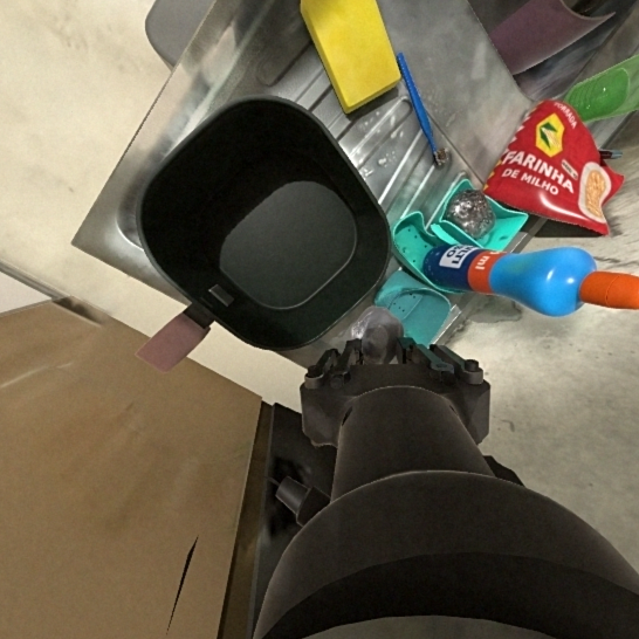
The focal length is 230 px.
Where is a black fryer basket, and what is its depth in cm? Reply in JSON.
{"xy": [227, 224], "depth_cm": 32.8}
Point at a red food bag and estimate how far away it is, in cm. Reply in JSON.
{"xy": [544, 158], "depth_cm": 34.4}
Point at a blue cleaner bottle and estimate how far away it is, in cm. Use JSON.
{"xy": [548, 276], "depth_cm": 20.4}
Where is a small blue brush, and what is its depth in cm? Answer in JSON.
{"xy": [421, 111], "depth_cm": 33.8}
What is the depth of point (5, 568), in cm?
44.1
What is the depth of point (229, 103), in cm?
19.8
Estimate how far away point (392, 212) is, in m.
0.379
